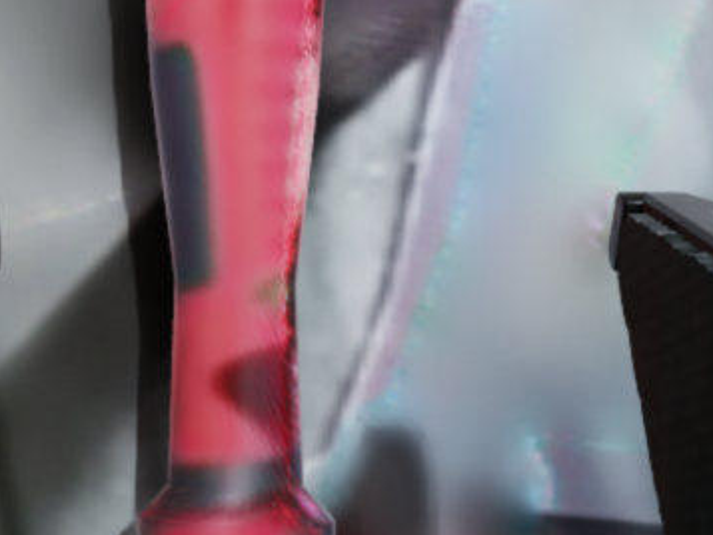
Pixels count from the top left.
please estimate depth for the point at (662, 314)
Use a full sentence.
The point at (662, 314) sits 101 mm from the camera.

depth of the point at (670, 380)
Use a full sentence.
The camera is separated from the point at (670, 380) by 99 mm.

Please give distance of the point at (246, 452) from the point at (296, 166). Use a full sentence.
The point at (246, 452) and the point at (296, 166) are 23 mm apart.

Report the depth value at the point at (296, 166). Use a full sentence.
Measured from the camera, the point at (296, 166) is 134 mm away.

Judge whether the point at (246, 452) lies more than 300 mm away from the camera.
no

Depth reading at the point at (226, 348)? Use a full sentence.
The point at (226, 348) sits 131 mm from the camera.

